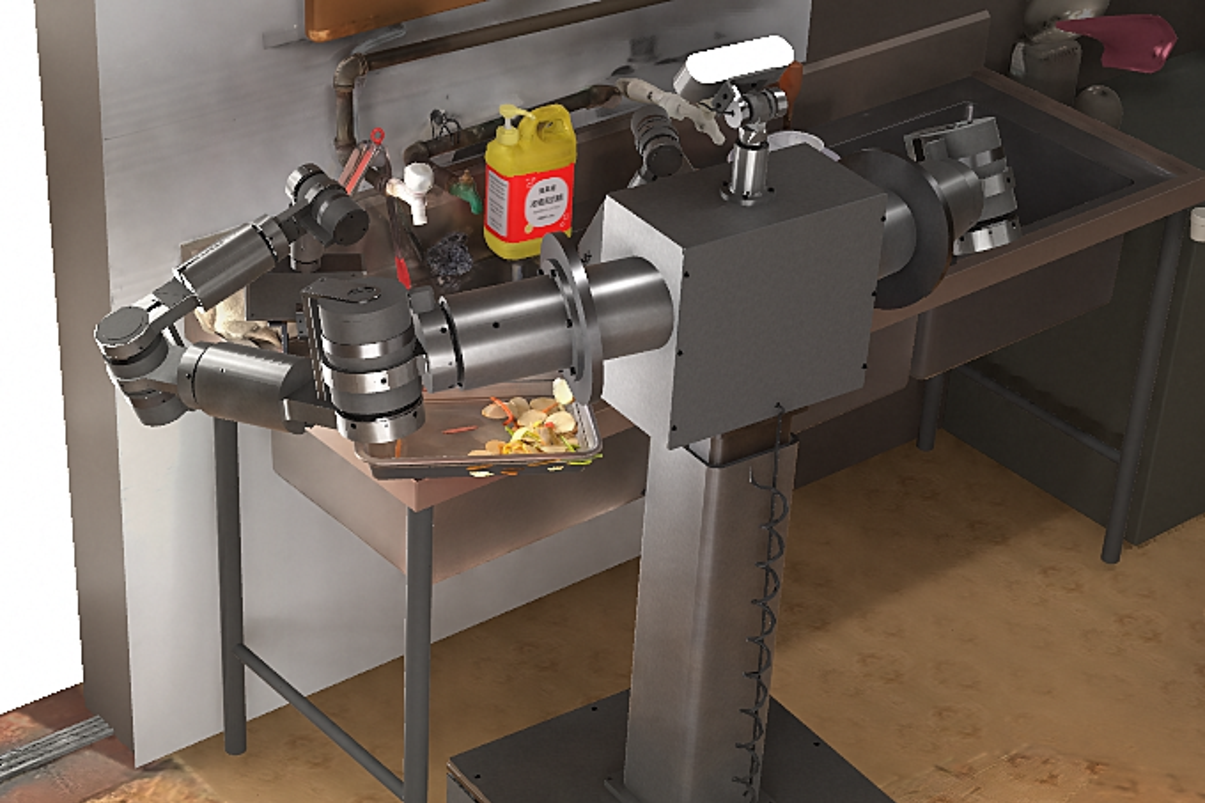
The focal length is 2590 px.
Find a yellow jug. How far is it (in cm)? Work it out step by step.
Pixel: (514, 202)
Edge pixels: (485, 180), (573, 182)
Size in the image = sqrt((573 - 485)^2 + (182 - 180)^2) = 88 px
Physical size: about 14.4 cm
Distance = focal length * physical size / size in the image = 2590 * 14.4 / 88 = 423.8 cm
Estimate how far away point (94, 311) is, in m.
4.00
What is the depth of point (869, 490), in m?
5.33
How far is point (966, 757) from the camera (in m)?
4.61
